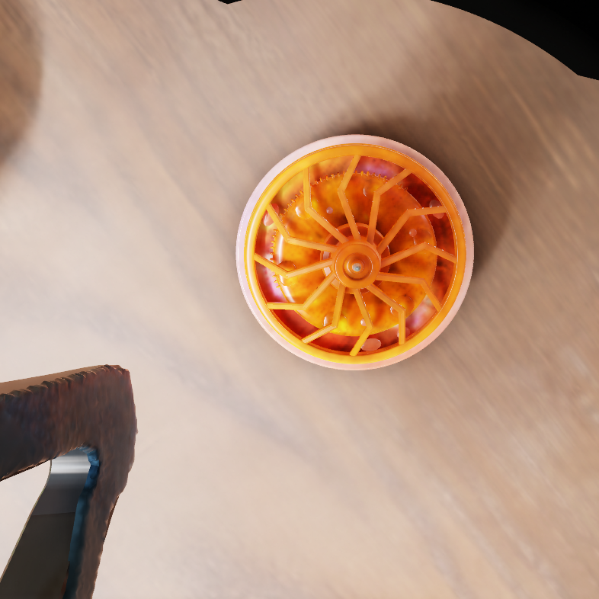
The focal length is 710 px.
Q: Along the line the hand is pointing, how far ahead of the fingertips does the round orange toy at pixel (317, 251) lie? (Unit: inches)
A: 2.1
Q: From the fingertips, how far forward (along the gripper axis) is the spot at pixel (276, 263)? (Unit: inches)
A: 2.1
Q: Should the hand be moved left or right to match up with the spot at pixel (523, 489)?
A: right
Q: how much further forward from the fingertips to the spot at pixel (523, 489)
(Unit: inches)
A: 2.6
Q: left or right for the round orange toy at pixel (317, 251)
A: left
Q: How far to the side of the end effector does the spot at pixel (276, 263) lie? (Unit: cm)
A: 2.0 to the left
